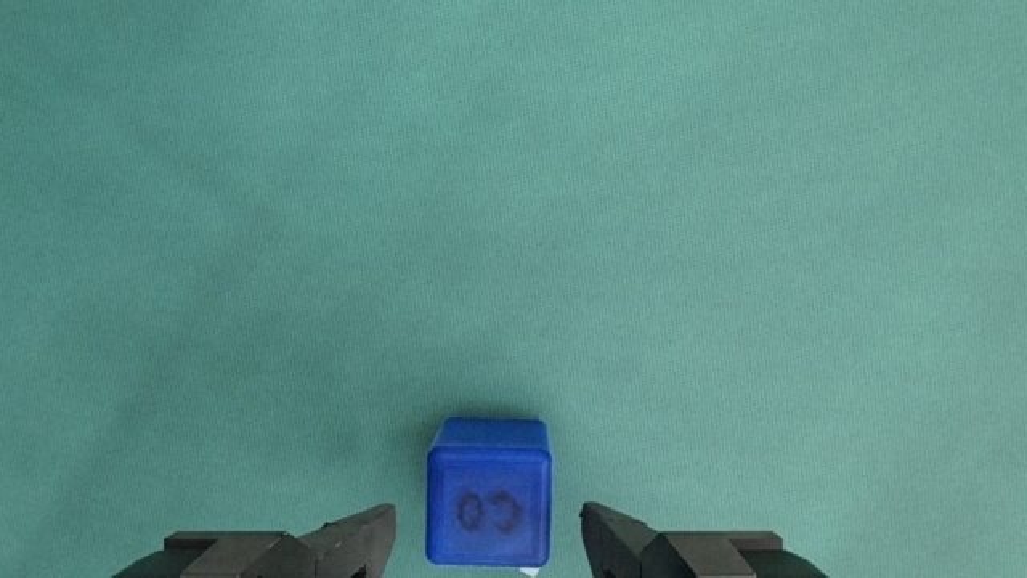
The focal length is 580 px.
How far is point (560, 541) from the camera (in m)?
0.23
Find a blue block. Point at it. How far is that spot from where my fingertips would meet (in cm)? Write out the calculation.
Where the fingertips would meet: at (488, 522), depth: about 18.8 cm
Blue block: at (467, 496), depth: about 18.4 cm
Forward = object depth - fingertip depth = 18.4 - 18.8 = -0.4 cm
Right of the fingertips: about -0.6 cm
Down from the fingertips: about -1.0 cm
Distance = sqrt(forward^2 + right^2 + down^2) = sqrt((-0.4)^2 + (-0.6)^2 + (-1.0)^2) = 1.2 cm
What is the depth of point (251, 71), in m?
0.22
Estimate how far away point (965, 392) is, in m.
0.22
